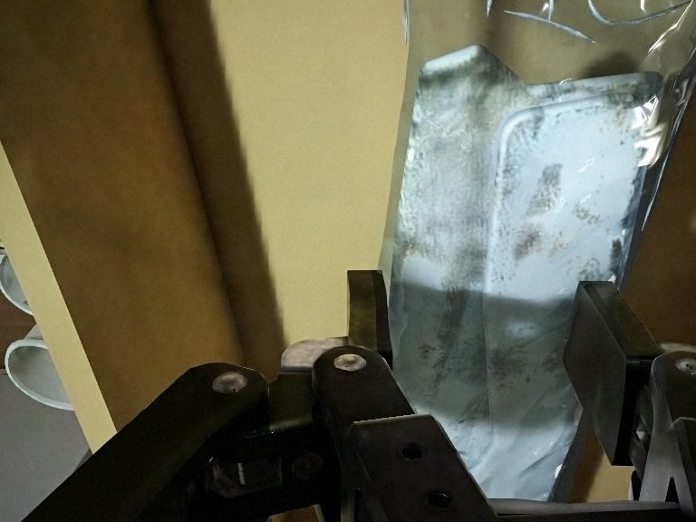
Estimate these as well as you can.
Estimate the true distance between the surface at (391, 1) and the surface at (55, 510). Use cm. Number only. 16.1
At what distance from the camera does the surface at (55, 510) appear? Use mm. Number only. 92
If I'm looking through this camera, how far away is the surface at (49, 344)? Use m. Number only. 0.205
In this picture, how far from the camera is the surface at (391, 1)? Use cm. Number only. 21.2
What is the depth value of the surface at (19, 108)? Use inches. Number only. 7.0
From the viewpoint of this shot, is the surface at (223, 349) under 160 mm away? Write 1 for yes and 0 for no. 0
